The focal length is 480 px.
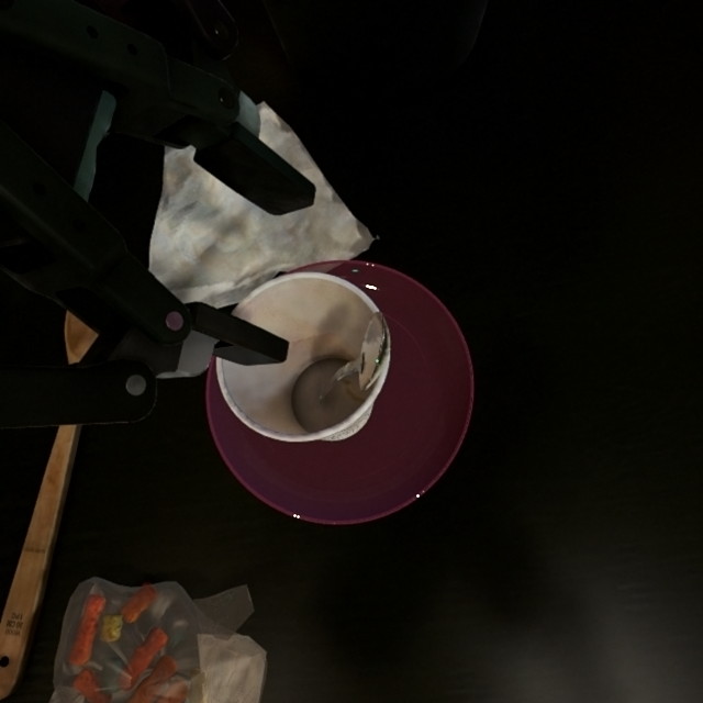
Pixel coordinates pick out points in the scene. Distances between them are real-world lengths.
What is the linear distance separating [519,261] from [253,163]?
27.1 centimetres

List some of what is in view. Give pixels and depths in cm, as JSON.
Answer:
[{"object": "wooden spoon", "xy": [11, 662], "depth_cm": 31.5}]

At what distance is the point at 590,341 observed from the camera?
1.141 feet

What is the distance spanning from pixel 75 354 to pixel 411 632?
12.37 inches

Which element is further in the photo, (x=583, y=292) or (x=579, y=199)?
(x=579, y=199)

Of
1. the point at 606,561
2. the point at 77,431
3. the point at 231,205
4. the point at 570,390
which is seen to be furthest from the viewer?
the point at 231,205

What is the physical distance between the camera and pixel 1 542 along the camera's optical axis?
1.141 feet

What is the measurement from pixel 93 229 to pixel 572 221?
36.4 centimetres

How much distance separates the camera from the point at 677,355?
0.338 meters

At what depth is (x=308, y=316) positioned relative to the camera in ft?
0.965

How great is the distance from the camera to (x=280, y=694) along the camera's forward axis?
0.301 m

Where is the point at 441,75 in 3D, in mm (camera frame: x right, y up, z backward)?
(77, 239, -418)

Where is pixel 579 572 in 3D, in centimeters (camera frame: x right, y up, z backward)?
(14.4, -13.9, -30.5)

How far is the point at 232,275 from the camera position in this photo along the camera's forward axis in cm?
38.1

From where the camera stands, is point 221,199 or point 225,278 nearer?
point 225,278

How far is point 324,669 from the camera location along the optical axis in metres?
0.303

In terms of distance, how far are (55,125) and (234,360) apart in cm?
8.1

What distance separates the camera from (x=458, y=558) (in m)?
0.314
